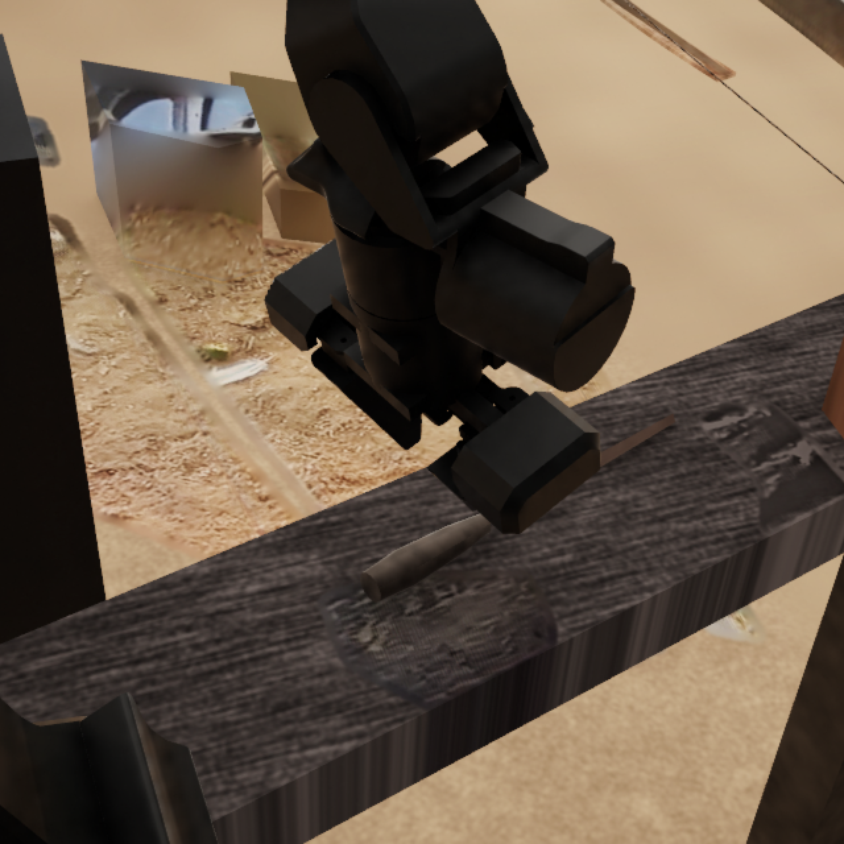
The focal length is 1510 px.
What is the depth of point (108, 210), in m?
2.400
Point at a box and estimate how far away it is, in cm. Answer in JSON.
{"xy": [165, 135], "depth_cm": 218.5}
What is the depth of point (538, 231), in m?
0.588
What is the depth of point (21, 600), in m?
1.044
